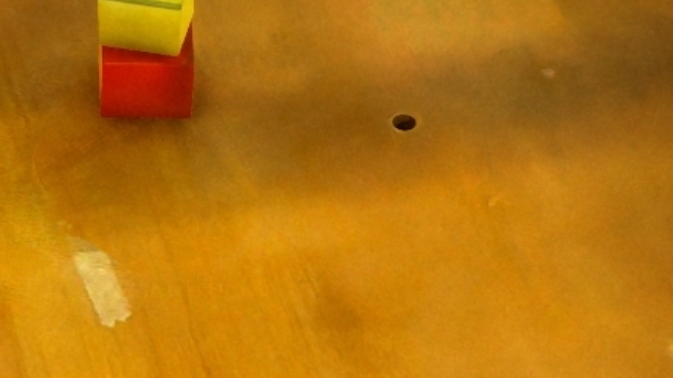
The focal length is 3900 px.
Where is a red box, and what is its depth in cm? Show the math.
Location: (127, 73)
Opposite edges: (99, 68), (195, 68)
Size in the image = 195 - 99 = 96 px
Actual size ≈ 3.8 cm
Distance from the camera = focal length * actual size / size in the image = 3900 * 3.8 / 96 = 154.4 cm
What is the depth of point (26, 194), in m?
1.54
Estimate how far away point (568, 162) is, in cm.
156.4
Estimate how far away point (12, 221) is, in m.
1.53
